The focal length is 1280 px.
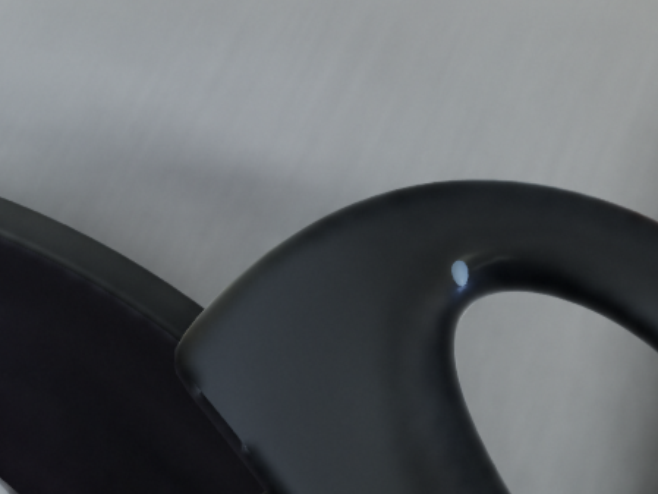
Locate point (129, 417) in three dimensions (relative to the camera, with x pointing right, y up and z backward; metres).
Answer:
(-0.035, -0.030, -0.223)

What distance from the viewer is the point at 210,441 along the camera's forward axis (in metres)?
0.211

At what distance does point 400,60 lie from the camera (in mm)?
282

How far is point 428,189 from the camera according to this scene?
0.460ft

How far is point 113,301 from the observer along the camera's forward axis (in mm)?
201

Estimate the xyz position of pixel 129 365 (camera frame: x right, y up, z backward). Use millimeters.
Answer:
(-33, -20, -213)

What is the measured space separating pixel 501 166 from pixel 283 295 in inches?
5.36

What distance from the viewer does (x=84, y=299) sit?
8.12 inches

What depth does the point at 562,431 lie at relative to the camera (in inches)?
9.58

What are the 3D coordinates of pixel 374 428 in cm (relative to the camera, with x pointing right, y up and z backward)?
(0.5, -1.8, -13.0)

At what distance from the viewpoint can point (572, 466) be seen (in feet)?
0.788

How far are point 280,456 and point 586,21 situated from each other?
17.5 cm

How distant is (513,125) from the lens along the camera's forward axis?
272 mm

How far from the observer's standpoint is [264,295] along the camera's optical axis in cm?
14.2
